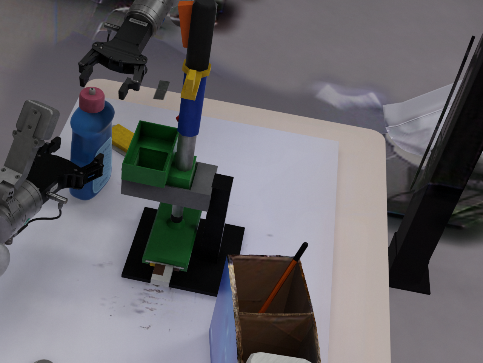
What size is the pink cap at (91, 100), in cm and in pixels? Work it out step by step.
Real size: about 3.9 cm
Endpoints: (91, 86), (91, 113)
Apparent size = 113 - 86 = 27 px
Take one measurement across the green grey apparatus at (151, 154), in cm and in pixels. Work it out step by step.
Real size: about 10.0 cm
Endpoints: (127, 149), (195, 163)
Apparent size = sqrt((195 - 127)^2 + (163 - 149)^2) = 69 px
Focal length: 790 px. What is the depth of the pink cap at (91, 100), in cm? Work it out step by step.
Distance = focal length * real size / apparent size = 790 * 3.9 / 27 = 114.1 cm
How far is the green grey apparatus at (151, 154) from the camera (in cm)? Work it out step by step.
Distance = focal length * real size / apparent size = 790 * 10.0 / 69 = 114.5 cm
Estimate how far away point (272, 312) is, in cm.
110.4
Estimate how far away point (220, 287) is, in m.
1.048
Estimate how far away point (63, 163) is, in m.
1.139
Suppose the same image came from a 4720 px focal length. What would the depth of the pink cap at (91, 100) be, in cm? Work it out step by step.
Distance = focal length * real size / apparent size = 4720 * 3.9 / 27 = 681.8 cm
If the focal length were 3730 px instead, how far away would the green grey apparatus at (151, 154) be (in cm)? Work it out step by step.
Distance = focal length * real size / apparent size = 3730 * 10.0 / 69 = 540.6 cm
